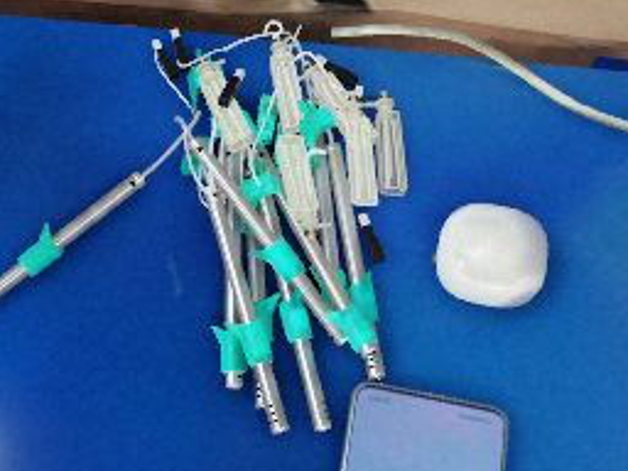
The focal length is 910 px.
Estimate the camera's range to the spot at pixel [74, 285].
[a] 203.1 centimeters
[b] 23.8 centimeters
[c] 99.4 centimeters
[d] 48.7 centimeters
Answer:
d
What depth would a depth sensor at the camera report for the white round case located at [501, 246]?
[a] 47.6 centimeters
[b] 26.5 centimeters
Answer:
a
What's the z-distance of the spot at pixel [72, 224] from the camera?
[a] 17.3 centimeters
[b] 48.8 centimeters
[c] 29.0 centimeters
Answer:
b
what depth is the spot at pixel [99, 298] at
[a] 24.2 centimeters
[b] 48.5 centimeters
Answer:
b
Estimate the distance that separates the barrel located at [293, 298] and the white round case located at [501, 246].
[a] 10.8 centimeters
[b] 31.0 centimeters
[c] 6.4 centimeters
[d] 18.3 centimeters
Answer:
a
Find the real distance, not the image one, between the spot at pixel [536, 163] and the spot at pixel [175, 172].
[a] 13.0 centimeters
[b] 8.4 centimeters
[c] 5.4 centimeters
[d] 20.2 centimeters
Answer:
d
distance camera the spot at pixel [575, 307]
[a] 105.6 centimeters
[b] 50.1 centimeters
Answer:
b
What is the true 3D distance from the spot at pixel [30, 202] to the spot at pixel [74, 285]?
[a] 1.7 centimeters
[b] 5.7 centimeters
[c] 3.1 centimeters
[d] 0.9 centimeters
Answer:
b
